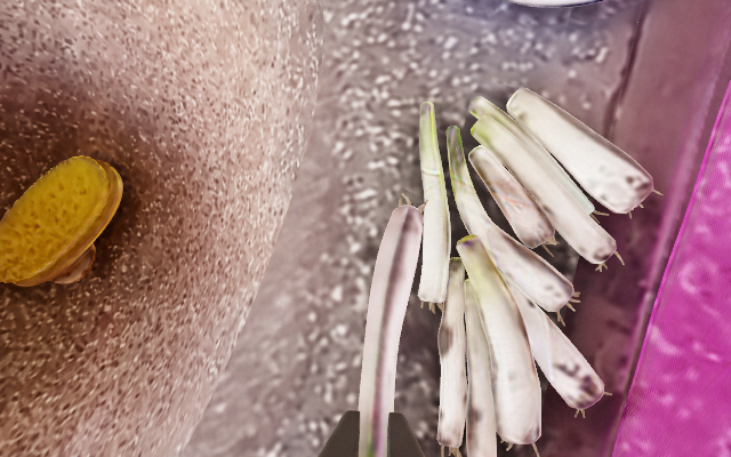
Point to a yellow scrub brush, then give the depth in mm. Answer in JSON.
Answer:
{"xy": [39, 229], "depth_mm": 387}

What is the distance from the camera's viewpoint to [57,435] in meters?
0.313

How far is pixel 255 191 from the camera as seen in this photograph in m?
0.297

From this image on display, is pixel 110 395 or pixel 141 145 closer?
pixel 110 395

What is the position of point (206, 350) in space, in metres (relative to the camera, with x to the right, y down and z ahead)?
(-0.092, 0.070, 0.279)

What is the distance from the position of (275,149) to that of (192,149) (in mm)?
140

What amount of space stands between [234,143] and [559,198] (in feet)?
0.762

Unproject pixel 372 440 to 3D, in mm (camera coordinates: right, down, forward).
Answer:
(2, 44, 101)

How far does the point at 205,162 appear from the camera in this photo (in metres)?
0.369

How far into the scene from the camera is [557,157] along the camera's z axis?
0.562 feet

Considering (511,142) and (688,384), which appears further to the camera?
(511,142)

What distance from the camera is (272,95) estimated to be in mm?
273

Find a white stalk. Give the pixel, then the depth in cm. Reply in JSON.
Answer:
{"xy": [384, 357], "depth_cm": 10.8}

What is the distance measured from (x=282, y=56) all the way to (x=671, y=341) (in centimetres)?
21.6

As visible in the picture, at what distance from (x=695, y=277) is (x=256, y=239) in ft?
0.696

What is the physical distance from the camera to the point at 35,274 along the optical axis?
1.311 ft

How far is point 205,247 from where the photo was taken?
0.356 metres

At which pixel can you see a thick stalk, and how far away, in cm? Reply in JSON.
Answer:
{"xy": [609, 189], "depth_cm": 16.0}

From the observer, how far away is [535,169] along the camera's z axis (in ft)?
0.538

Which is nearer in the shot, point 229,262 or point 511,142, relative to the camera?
point 511,142
